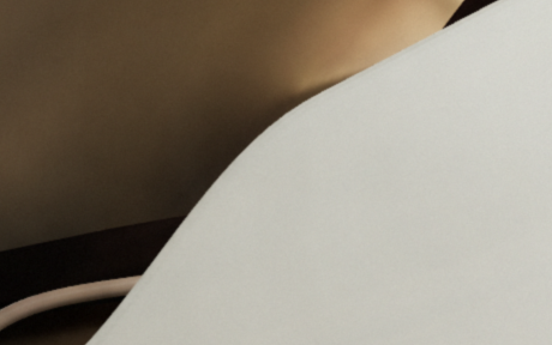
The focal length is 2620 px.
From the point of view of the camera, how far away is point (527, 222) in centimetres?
51.9

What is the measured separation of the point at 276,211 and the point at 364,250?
0.79 inches

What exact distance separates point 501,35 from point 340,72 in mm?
823

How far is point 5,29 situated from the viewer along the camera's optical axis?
139.4 centimetres

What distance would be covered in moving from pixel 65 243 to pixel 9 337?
0.06 m

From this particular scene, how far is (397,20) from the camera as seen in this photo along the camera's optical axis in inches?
53.69

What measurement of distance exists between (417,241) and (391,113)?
2.8 cm

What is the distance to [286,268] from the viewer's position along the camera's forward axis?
0.52 metres

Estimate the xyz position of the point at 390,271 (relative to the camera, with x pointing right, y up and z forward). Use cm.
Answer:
(2.3, -2.0, 51.9)

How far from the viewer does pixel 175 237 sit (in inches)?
20.80

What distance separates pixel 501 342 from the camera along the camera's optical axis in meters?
0.51

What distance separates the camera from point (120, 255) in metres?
1.31

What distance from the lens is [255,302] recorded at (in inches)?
20.50

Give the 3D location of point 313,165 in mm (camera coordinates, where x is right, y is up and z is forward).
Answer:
(8, 1, 530)

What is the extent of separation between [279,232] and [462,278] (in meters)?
0.04

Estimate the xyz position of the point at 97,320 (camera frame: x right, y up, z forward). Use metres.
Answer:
(-0.090, -0.075, 1.325)

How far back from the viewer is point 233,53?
1370 millimetres
